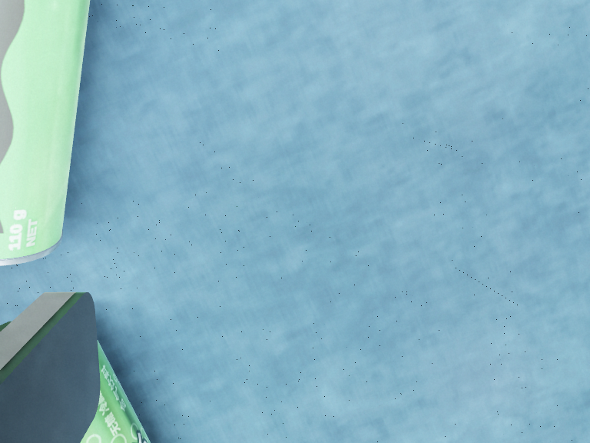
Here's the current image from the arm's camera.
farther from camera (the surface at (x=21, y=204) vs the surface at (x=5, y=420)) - the surface at (x=21, y=204)
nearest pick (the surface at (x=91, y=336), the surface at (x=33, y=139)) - the surface at (x=91, y=336)
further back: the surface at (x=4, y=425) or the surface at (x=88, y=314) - the surface at (x=88, y=314)
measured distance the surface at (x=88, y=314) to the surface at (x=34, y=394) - 24 mm
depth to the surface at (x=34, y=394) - 85 mm
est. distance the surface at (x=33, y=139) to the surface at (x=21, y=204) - 27 mm
